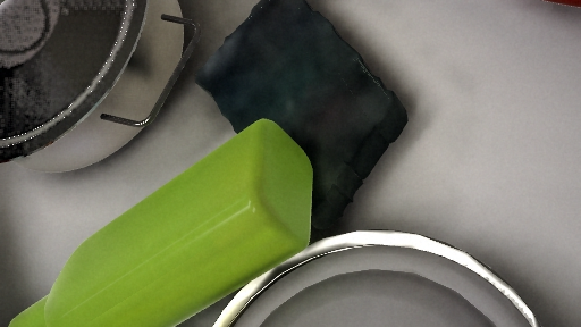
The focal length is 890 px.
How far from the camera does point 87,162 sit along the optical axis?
12.28 inches

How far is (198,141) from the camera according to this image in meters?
0.305

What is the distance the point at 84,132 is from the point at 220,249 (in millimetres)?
91

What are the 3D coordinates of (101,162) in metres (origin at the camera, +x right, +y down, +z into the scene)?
(-0.068, 0.000, 0.319)

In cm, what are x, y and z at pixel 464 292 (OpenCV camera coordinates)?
(4.2, 3.1, 21.4)

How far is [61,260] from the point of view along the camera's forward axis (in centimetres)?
30.9

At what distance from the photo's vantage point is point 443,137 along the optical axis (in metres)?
0.267

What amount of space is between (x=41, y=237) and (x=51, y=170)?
24 mm

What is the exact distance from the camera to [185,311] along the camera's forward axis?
245 mm

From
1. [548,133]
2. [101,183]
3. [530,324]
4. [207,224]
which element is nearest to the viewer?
[530,324]

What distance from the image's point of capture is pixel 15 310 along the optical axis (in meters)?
0.308

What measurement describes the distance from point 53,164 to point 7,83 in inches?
1.38

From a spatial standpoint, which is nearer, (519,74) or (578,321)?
(578,321)

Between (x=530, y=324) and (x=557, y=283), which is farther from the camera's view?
(x=557, y=283)

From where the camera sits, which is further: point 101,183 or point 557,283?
point 101,183

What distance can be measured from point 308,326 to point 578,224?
0.079m

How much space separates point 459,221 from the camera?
25.5 centimetres

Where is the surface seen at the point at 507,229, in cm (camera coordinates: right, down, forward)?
(6.1, 1.9, 24.8)

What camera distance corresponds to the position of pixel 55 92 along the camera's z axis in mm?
282

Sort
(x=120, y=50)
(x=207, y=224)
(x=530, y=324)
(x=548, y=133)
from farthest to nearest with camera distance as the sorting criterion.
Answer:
(x=120, y=50) → (x=548, y=133) → (x=207, y=224) → (x=530, y=324)

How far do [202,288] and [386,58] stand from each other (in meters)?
0.099

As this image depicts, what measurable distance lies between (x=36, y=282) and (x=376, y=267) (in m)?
0.139

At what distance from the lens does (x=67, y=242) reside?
0.311 metres
